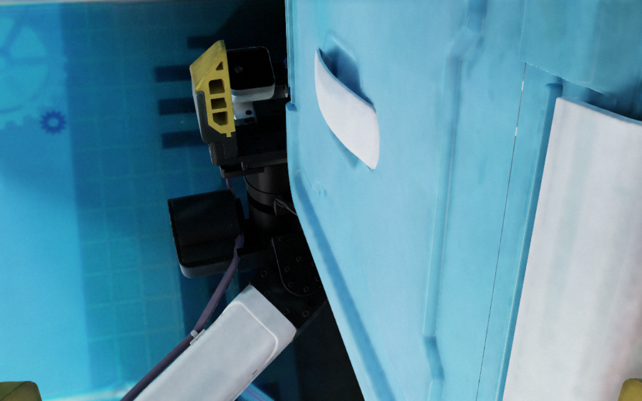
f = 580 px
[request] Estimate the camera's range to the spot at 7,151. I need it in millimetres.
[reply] 681
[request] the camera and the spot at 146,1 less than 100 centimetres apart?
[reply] yes
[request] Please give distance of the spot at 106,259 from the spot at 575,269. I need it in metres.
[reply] 0.661
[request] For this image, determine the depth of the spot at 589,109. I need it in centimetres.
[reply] 8.6
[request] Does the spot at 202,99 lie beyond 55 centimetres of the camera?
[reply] no
